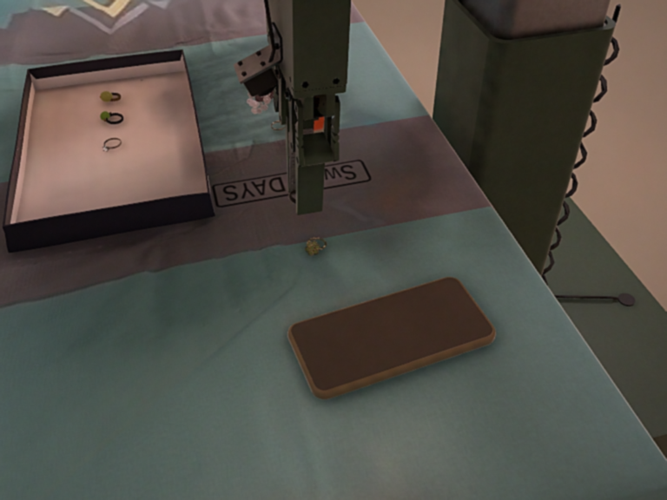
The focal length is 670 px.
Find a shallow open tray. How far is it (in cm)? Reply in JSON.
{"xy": [160, 163], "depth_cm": 73.1}
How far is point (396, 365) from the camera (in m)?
0.521
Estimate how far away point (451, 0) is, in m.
0.761
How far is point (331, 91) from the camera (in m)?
0.486
